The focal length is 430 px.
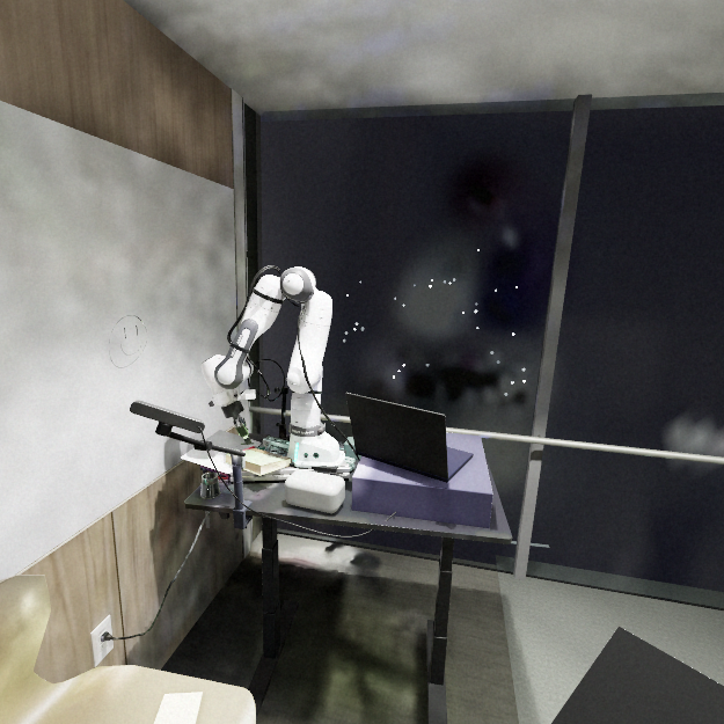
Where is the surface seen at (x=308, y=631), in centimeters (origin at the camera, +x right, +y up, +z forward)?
(-25.9, -131.6, 207.6)

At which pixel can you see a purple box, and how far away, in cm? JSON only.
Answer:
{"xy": [455, 505], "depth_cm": 133.1}

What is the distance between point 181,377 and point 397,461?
3.320ft

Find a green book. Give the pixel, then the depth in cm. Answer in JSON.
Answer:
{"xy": [254, 460], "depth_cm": 153.6}

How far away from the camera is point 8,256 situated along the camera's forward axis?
42.80 inches

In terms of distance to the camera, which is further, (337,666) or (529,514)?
(529,514)

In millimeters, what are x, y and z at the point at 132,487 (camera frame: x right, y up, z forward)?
(-854, -468, 1591)

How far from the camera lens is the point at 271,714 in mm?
1685

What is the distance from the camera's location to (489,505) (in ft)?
4.298

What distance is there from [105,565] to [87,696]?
59.9 cm

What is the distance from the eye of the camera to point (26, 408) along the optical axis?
45.75 inches

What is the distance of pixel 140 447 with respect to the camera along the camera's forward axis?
1618 millimetres

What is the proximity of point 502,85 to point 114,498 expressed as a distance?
7.527 ft

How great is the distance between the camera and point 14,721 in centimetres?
88.6

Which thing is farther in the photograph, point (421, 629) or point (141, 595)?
point (421, 629)

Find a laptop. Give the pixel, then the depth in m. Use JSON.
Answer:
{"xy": [410, 444], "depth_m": 1.375}

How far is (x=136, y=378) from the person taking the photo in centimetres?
156.6

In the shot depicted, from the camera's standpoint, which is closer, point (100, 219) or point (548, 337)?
point (100, 219)

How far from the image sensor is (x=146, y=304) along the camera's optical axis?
5.217 ft

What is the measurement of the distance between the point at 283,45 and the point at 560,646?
288.0cm

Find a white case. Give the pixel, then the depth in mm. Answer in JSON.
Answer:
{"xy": [300, 495], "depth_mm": 1385}
